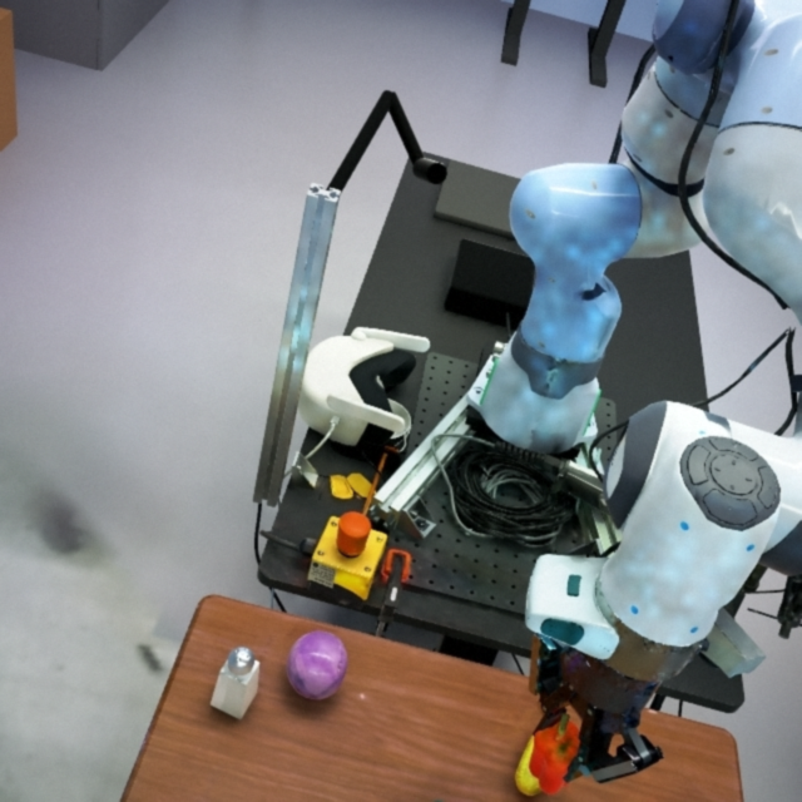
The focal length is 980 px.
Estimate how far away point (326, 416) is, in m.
1.310
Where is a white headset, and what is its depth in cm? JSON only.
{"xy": [366, 355], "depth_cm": 137.9}
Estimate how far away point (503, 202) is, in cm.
192.9
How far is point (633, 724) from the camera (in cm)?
77.9
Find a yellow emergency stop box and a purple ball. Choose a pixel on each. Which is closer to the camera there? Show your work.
Yellow emergency stop box: at (335, 567), depth ~ 111.5 cm
Purple ball: at (322, 658), depth ~ 96.5 cm
Compare the depths: 96.5 < 111.5
Answer: purple ball
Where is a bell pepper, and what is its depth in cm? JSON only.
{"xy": [553, 760], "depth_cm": 84.5}
